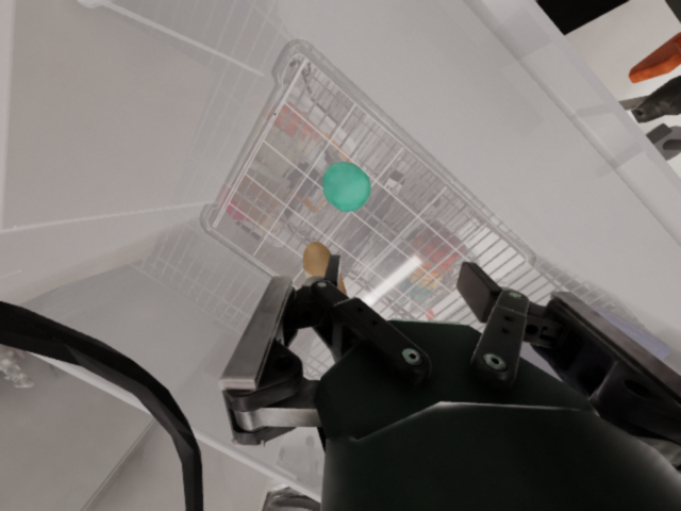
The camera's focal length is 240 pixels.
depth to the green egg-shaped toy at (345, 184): 30.1 centimetres
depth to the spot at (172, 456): 77.2 centimetres
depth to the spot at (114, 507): 63.8 centimetres
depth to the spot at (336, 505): 4.6 centimetres
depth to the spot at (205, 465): 80.6 centimetres
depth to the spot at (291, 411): 7.3 centimetres
